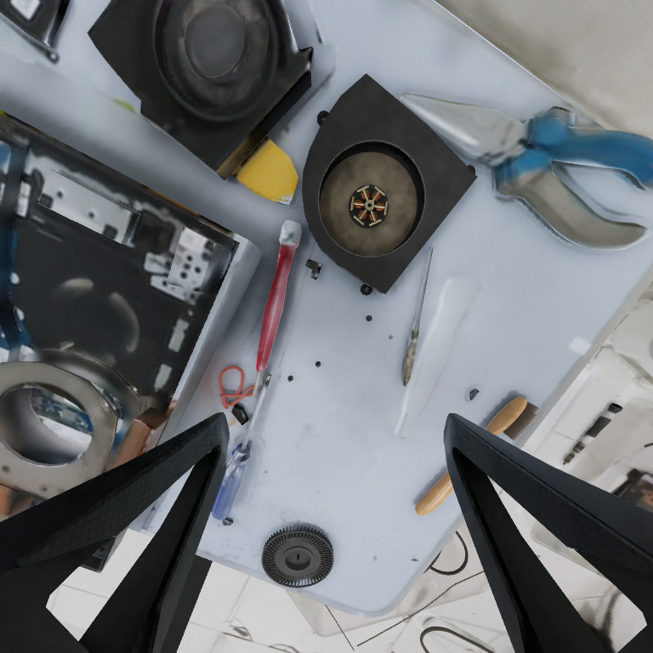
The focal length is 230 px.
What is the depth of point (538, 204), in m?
0.133
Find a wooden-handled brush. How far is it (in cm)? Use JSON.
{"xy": [514, 423], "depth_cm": 15.9}
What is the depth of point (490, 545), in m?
0.065
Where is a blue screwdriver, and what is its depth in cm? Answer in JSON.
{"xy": [230, 482], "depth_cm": 16.0}
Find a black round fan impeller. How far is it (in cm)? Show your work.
Location: (297, 553)
Edge pixels: (261, 556), (334, 556)
Size in the image = 334 - 261 = 73 px
True size ≈ 5.9 cm
Distance = focal length · true size / size in the image = 230 · 5.9 / 73 = 18.6 cm
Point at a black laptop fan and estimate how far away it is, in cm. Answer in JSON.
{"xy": [245, 67], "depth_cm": 11.8}
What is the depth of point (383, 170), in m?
0.135
